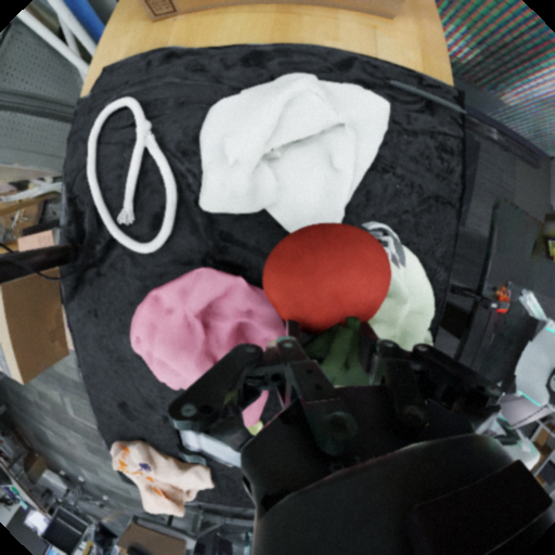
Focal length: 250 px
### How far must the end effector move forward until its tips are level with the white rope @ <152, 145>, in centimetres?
Approximately 13.0 cm

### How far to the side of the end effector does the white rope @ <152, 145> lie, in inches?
7.4 in to the left

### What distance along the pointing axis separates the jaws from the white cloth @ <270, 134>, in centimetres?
Approximately 8.3 cm

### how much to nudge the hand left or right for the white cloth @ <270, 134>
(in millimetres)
39 mm to the left

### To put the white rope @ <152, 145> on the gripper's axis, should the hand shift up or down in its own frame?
Up

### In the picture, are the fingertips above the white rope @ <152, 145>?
No

